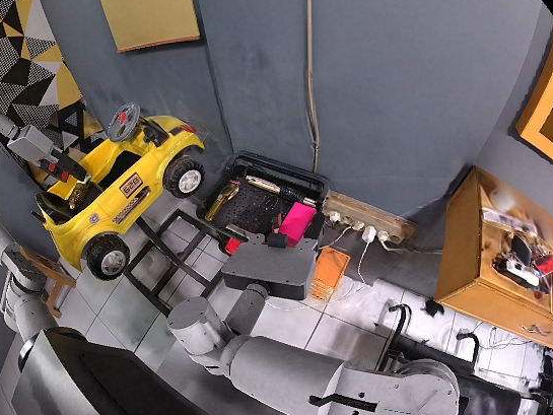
Operator: From the camera, how far is the spot at (129,401)?
Robot: 193 millimetres
Operator: How much distance separates the camera from the yellow toy car at (92,229)?
Robot: 570 millimetres
Operator: How far into the scene is the black cart tray at (233,168), counting from the camera?
Robot: 883 millimetres
Operator: Distance of the spot at (129,5) from the lens?
Robot: 501 millimetres
Operator: Can you tell me which is farther away, the spot at (246,291) or the spot at (386,401)?
Robot: the spot at (246,291)
Operator: Which sits in front relative to the camera, the spot at (192,173) or the spot at (404,413)?
Robot: the spot at (404,413)
Operator: camera to the spot at (243,152) distance pls
Robot: 847 millimetres
